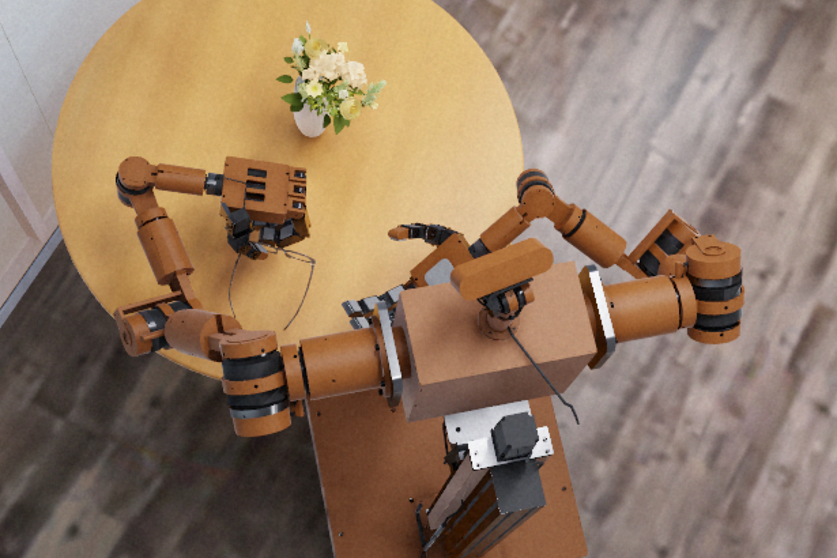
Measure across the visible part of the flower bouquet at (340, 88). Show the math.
Actual size ≈ 21.8 cm
Edge pixels: (283, 57), (376, 108)
Size in the image = √((376 - 283)² + (108 - 57)²) = 106 px
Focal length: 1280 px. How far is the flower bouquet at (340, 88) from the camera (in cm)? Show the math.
Distance from the camera = focal length × actual size / size in the image = 1280 × 21.8 / 106 = 263.2 cm
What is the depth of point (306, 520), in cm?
325.8
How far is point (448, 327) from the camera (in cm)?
205.6
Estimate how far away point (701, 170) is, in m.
3.660
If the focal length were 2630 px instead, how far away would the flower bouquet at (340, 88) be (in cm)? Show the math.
Distance from the camera = focal length × actual size / size in the image = 2630 × 21.8 / 106 = 540.9 cm
